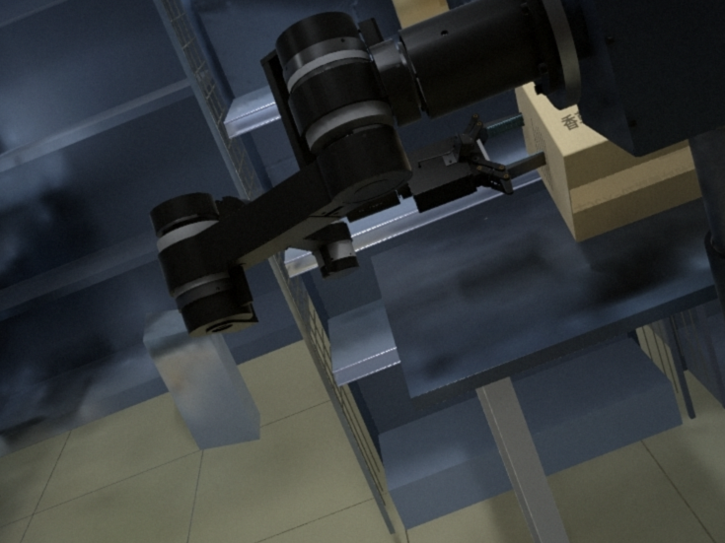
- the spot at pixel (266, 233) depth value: 0.92 m.
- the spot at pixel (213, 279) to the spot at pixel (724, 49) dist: 0.56 m.
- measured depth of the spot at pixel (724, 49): 0.81 m.
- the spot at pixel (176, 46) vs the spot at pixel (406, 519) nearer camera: The spot at pixel (176, 46).
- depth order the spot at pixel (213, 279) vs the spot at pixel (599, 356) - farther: The spot at pixel (599, 356).
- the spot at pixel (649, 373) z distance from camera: 2.11 m.
